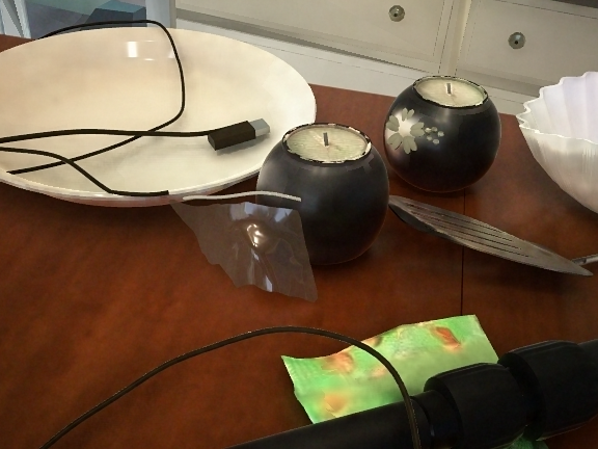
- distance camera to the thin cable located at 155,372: 26cm
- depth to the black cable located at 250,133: 42cm
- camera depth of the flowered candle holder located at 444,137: 38cm
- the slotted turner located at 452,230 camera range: 34cm
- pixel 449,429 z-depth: 23cm
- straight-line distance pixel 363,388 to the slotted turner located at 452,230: 10cm
